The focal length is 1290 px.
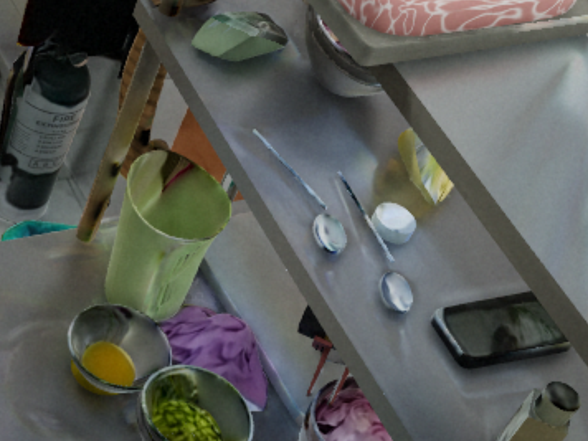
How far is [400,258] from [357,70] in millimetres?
250

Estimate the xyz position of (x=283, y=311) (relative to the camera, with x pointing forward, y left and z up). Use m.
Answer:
(2.012, 0.017, -0.141)

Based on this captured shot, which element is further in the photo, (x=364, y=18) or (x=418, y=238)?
(x=418, y=238)

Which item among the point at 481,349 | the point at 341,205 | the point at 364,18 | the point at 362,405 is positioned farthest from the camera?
the point at 362,405

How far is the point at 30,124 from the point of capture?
9.362 feet

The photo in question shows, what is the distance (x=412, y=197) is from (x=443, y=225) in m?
0.053

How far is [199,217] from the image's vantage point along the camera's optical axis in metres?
1.929

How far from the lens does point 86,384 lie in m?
1.797

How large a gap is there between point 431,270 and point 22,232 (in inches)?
47.62

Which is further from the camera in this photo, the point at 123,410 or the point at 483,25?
the point at 123,410

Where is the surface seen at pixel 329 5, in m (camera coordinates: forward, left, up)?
(1.273, -0.035, 0.213)

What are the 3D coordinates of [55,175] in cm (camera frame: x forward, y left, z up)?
(302.0, 56.1, 10.5)

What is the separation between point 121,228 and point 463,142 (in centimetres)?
72.1

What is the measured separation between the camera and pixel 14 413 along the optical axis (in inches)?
68.60

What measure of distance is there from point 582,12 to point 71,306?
2.867 feet

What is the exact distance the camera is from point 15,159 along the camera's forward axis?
2.942 metres

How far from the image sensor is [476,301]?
149.3 cm

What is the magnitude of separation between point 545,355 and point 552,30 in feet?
1.224

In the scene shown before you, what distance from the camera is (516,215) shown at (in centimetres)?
119.1

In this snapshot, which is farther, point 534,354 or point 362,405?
point 362,405

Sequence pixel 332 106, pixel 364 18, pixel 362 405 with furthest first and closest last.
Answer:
pixel 362 405 → pixel 332 106 → pixel 364 18

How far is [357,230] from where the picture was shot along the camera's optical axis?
1524mm

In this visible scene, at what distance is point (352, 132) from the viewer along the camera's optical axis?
1646mm
